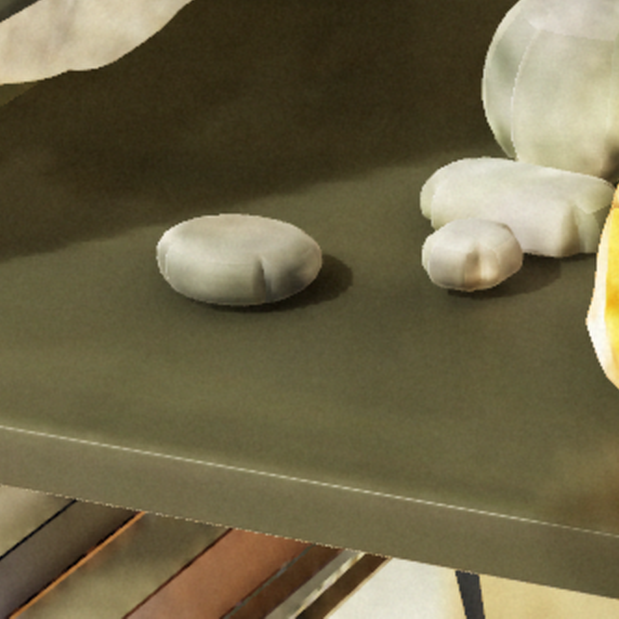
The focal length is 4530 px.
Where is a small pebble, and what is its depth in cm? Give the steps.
Location: (489, 259)
Endpoints: (421, 254), (521, 254)
Span in the image = 521 - 421 = 100 px
Actual span ≈ 2.4 cm
Distance from the camera = focal length · actual span / span in the image = 4530 · 2.4 / 100 = 108.7 cm
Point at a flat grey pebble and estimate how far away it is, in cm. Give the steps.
Location: (250, 263)
Endpoints: (158, 259), (321, 259)
Span in the image = 321 - 158 = 163 px
Actual span ≈ 3.9 cm
Distance from the camera = focal length · actual span / span in the image = 4530 · 3.9 / 163 = 108.4 cm
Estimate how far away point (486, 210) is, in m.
1.090
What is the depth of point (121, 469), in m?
1.012
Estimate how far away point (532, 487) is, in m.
0.968
